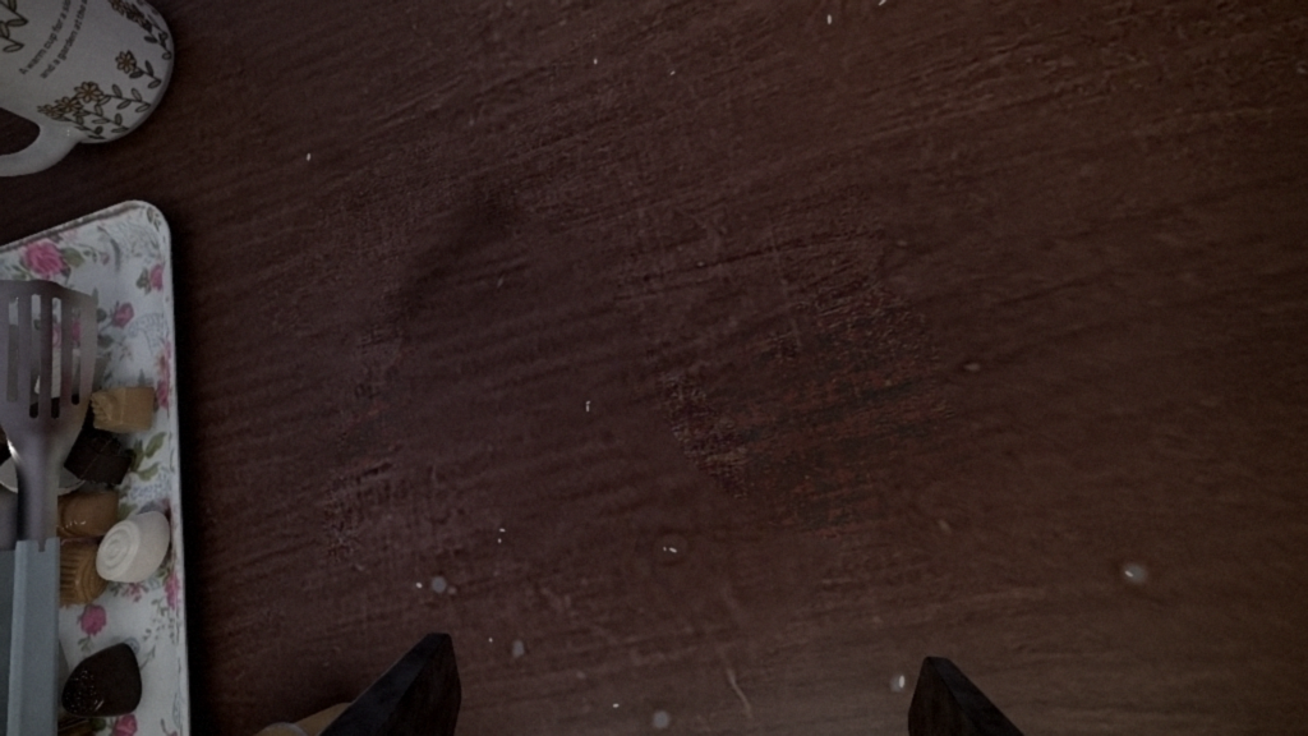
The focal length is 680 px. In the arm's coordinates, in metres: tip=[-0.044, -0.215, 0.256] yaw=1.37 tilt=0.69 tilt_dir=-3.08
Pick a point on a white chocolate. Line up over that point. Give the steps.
White chocolate: pixel (137, 537)
Spot straight below the gripper: (776, 556)
Error right in the image ≈ -0.288 m
Error up in the image ≈ -0.009 m (measured parallel to the ground, though from here the point appears above the landing spot)
Image right, in the arm's axes = (cos(yaw), sin(yaw)) = (cos(1.37), sin(1.37)) = (0.199, 0.980)
Image up, in the arm's axes = (-sin(yaw), cos(yaw)) = (-0.980, 0.199)
Move = error right * image right + error up * image up = -0.288 * (0.199, 0.980) + (-0.009) * (-0.980, 0.199) = (-0.048, -0.284) m
New position = tip + move = (-0.044, -0.215) + (-0.048, -0.284) = (-0.092, -0.499) m
Distance to move = sqrt((-0.048)^2 + (-0.284)^2) = 0.288 m
Lined up already (within 0.02 m)? 0.288 >= 0.02, so no
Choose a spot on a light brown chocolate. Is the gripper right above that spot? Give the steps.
Light brown chocolate: pixel (134, 415)
Spot straight below the gripper: (776, 556)
Error right in the image ≈ -0.312 m
Error up in the image ≈ 0.048 m
Image right, in the arm's axes = (cos(yaw), sin(yaw)) = (cos(1.37), sin(1.37)) = (0.199, 0.980)
Image up, in the arm's axes = (-sin(yaw), cos(yaw)) = (-0.980, 0.199)
Move = error right * image right + error up * image up = -0.312 * (0.199, 0.980) + 0.048 * (-0.980, 0.199) = (-0.109, -0.296) m
New position = tip + move = (-0.044, -0.215) + (-0.109, -0.296) = (-0.153, -0.511) m
Distance to move = sqrt((-0.109)^2 + (-0.296)^2) = 0.315 m
Lined up (within 0.02 m)? 0.315 >= 0.02, so no
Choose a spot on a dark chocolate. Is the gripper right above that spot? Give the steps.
Dark chocolate: pixel (104, 455)
Spot straight below the gripper: (776, 556)
Error right in the image ≈ -0.319 m
Error up in the image ≈ 0.027 m
Image right, in the arm's axes = (cos(yaw), sin(yaw)) = (cos(1.37), sin(1.37)) = (0.199, 0.980)
Image up, in the arm's axes = (-sin(yaw), cos(yaw)) = (-0.980, 0.199)
Move = error right * image right + error up * image up = -0.319 * (0.199, 0.980) + 0.027 * (-0.980, 0.199) = (-0.090, -0.307) m
New position = tip + move = (-0.044, -0.215) + (-0.090, -0.307) = (-0.134, -0.522) m
Distance to move = sqrt((-0.090)^2 + (-0.307)^2) = 0.320 m
Lined up (within 0.02 m)? 0.320 >= 0.02, so no
